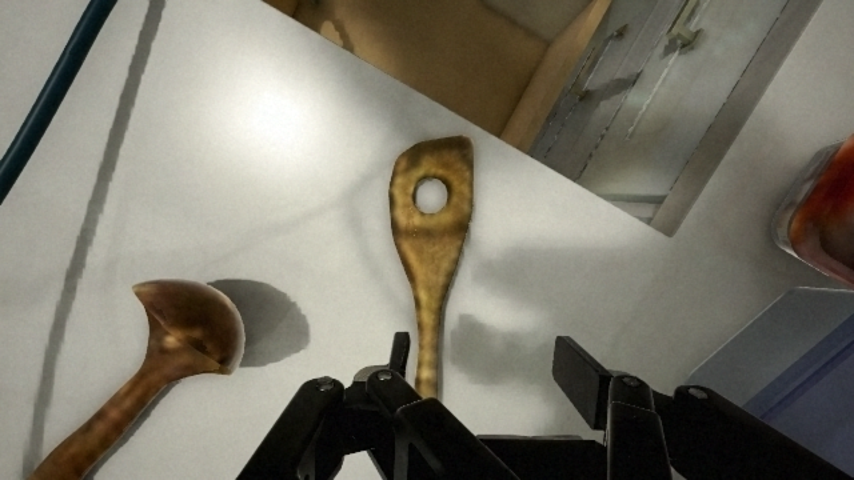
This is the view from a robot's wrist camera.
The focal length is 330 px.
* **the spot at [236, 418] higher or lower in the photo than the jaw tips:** lower
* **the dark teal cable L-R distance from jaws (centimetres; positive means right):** -25
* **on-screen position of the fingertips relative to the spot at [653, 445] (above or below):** above
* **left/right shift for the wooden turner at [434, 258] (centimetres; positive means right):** -2
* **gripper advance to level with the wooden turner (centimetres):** 8
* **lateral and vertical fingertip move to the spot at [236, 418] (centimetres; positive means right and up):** [-17, -10]
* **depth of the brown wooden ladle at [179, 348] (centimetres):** 24
